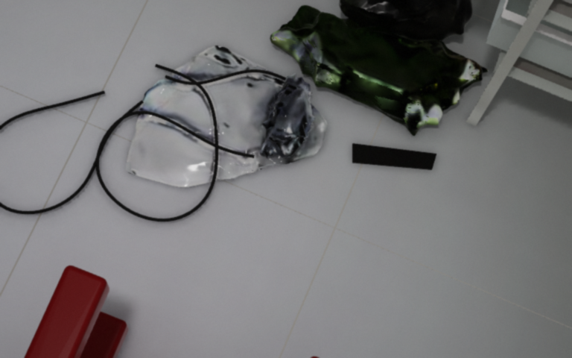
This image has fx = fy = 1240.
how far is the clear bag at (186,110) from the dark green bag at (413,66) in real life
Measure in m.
0.28 metres

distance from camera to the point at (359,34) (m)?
1.51 metres

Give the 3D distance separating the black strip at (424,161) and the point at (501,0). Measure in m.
0.25 metres

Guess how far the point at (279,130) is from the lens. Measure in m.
1.50 metres

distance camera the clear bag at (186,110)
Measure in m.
1.53 metres

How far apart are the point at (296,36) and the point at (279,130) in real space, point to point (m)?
0.12 metres

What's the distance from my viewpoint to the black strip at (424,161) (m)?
1.53 metres

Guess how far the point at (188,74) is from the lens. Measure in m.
1.54 metres

